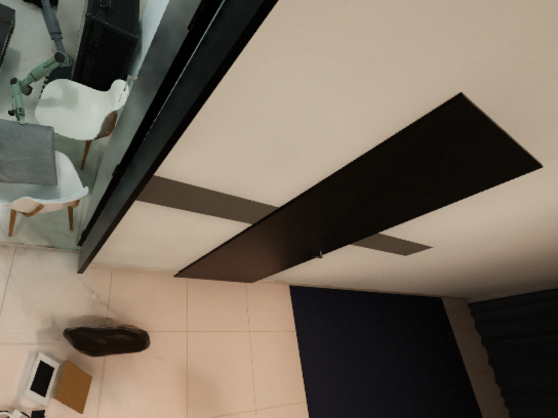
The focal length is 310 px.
What's the length of the vector from the white box at (39, 378) to the gray cushion at (20, 165)?
Roughly 1.20 m.

Along the viewing direction, how far away is the brown box at (75, 385)?
It's 1.55 m away.

Am I right that the tall transport case at (108, 52) is closer to the camera than the gray cushion at (20, 165), or not? Write 1 for yes and 0 for no.
0

Tell me the distance from the viewpoint to the chair at (86, 107).
I'd estimate 2.04 m.

From this vantage point, how far off is the surface at (308, 249)?
It's about 2.17 m away.

Tell me by how much the surface at (253, 265) is farther from the camera than the surface at (311, 157).
1.15 m, approximately.

How far does the camera sit from the white box at (39, 378)?
Around 1.53 m.

